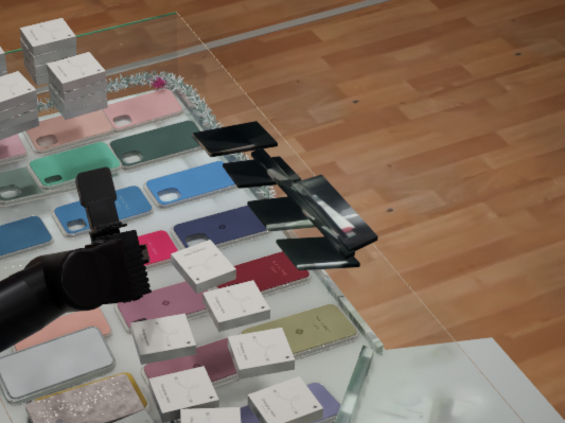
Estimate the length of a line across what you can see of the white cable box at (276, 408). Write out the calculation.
True size ≈ 8.2 cm
Edges: (256, 416), (313, 396)
Size in pixels = √((313 − 256)² + (416 − 396)²) = 60 px
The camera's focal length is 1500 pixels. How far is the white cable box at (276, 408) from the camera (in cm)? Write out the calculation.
Distance from the camera = focal length × true size / size in pixels = 1500 × 8.2 / 60 = 205.0 cm
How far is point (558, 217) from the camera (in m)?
3.89
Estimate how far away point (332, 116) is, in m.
4.25
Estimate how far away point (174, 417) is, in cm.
201.7
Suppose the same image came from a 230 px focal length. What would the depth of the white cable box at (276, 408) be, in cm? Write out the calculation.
Distance from the camera = focal length × true size / size in pixels = 230 × 8.2 / 60 = 31.4 cm
